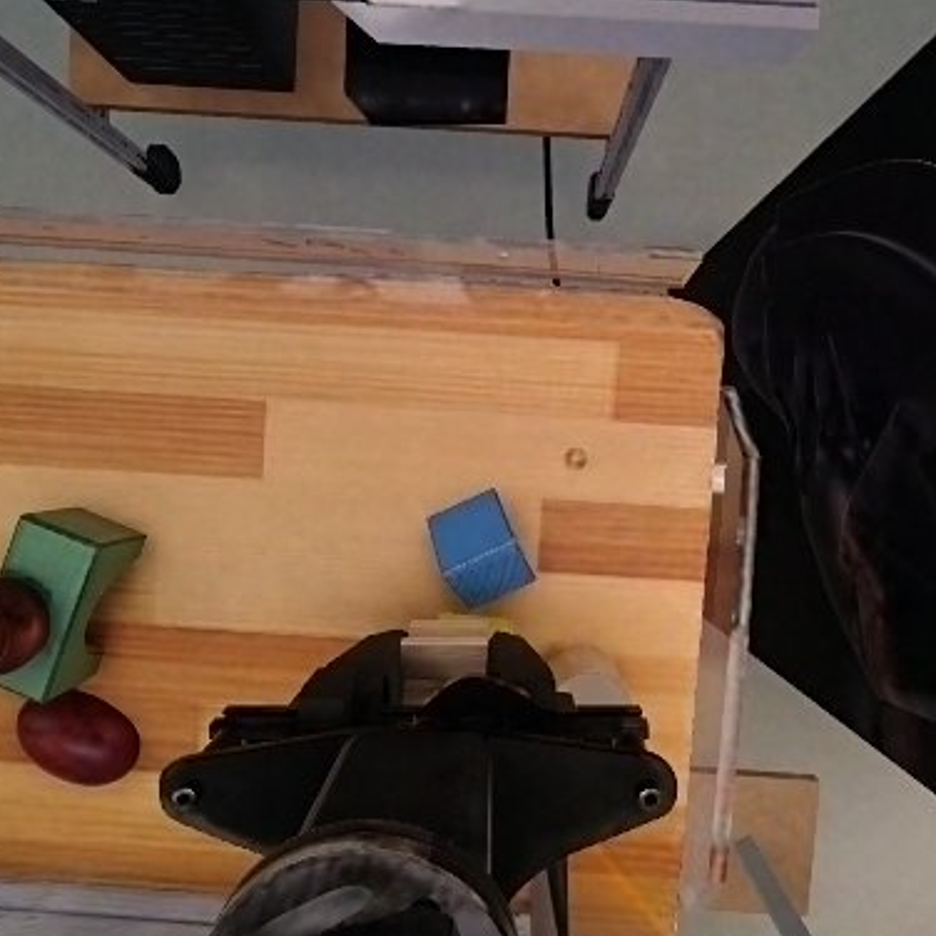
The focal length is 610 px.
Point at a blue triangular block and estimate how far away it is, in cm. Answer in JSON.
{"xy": [471, 536], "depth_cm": 22.2}
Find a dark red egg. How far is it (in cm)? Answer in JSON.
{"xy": [73, 743], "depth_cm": 22.8}
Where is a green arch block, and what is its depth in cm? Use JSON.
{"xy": [70, 543], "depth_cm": 20.9}
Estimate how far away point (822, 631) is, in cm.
44.1
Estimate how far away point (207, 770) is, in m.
0.120
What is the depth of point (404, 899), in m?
0.074
